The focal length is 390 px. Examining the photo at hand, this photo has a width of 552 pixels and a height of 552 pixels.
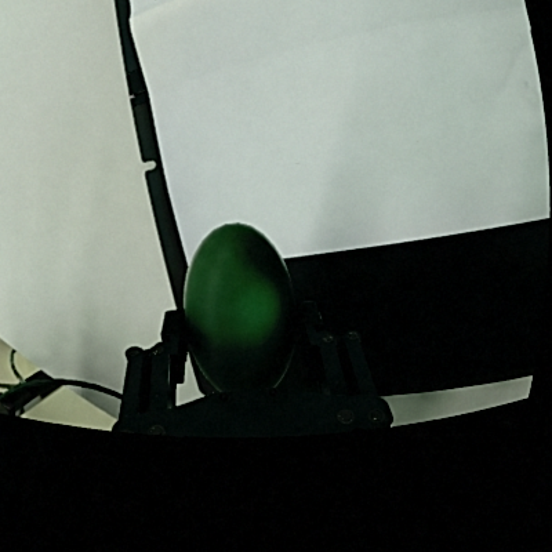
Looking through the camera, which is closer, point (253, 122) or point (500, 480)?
point (500, 480)

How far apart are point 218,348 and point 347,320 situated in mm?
118

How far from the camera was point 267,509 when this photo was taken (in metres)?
0.02

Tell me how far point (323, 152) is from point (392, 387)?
16.7cm

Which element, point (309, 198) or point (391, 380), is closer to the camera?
point (309, 198)

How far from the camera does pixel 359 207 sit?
0.23 m

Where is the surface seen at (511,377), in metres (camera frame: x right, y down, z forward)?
(0.166, 0.076, 0.239)

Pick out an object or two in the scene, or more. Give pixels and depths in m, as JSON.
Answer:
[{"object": "dark green ellipsoid", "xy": [257, 300], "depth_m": 0.156}]

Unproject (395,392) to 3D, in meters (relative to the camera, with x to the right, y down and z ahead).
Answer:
(0.085, 0.085, 0.265)

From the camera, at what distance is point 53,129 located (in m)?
0.28

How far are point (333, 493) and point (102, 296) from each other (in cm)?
33.0

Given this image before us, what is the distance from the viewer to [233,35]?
20.8cm

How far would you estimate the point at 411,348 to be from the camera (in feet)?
0.82

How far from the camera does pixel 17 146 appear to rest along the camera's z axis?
0.29 m

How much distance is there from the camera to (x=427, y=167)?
210mm

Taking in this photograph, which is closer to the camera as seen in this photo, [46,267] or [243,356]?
[243,356]

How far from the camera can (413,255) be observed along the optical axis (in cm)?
23.3

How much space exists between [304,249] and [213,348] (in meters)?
0.11
